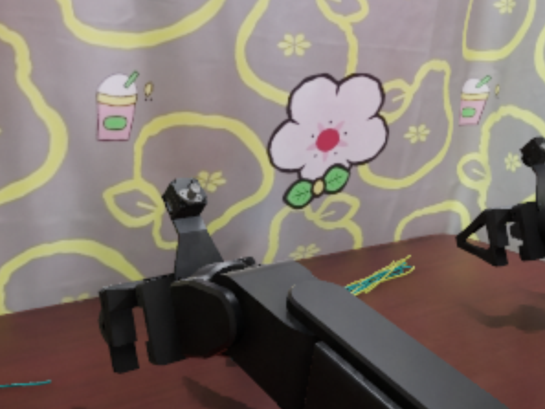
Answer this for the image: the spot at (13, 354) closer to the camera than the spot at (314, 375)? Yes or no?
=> No.
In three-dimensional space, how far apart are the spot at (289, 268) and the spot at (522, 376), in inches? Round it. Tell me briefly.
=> About 14 in.
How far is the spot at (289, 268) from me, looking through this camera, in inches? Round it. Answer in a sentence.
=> That's 19 in.
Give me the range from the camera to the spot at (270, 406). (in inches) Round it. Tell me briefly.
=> About 25 in from the camera.
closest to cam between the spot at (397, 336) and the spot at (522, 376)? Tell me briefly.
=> The spot at (397, 336).
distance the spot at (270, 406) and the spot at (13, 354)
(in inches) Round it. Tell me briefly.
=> 11 in or so.
